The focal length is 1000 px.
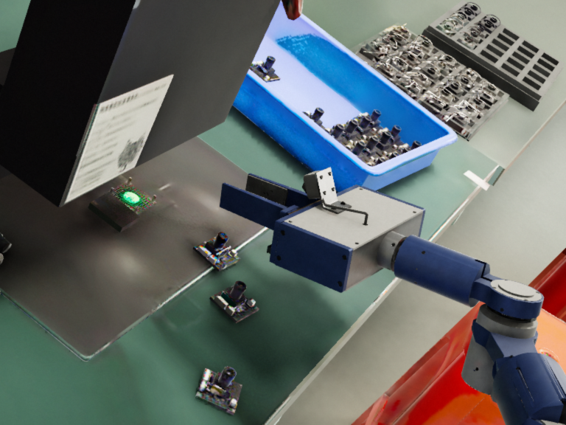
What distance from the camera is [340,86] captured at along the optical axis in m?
1.49

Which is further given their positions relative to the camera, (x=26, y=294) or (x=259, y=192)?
(x=259, y=192)

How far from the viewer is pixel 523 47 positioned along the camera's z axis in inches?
75.87

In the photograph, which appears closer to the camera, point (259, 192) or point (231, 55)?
point (231, 55)

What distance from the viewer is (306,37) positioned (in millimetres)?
1498

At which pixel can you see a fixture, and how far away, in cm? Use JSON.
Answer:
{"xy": [116, 209], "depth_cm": 103.2}

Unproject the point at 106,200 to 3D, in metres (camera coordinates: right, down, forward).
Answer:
(-0.183, -0.013, 1.036)

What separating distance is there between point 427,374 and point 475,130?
603 mm

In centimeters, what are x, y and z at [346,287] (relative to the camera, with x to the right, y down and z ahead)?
(5.9, 6.9, 91.8)

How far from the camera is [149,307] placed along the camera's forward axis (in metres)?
0.95

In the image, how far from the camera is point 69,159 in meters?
0.79

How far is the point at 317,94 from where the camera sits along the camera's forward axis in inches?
57.20

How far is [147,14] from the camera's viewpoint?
738 millimetres

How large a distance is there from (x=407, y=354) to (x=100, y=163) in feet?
5.36

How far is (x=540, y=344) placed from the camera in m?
1.72

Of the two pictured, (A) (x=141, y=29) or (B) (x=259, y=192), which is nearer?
(A) (x=141, y=29)

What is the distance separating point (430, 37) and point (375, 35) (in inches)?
5.75

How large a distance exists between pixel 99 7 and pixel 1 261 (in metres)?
0.29
